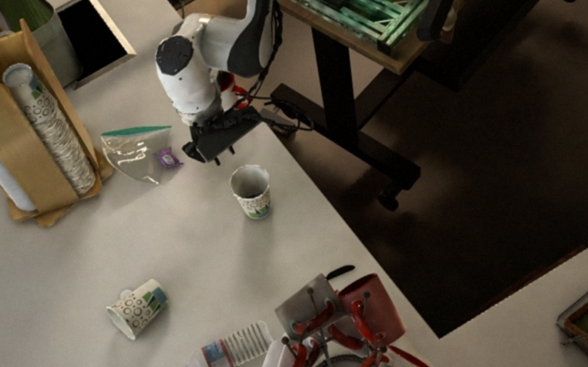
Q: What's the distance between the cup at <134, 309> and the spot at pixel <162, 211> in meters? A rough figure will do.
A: 0.3m
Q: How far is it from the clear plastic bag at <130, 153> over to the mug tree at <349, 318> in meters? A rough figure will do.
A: 0.7m
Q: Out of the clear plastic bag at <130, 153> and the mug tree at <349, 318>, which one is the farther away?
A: the clear plastic bag
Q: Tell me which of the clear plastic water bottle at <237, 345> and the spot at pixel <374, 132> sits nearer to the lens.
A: the clear plastic water bottle at <237, 345>
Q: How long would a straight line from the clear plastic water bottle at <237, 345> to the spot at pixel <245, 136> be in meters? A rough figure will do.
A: 0.5m
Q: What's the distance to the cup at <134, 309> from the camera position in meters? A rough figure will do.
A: 1.8m
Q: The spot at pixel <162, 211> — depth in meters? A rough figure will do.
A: 2.0m
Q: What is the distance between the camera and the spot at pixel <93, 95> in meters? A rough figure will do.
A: 2.2m
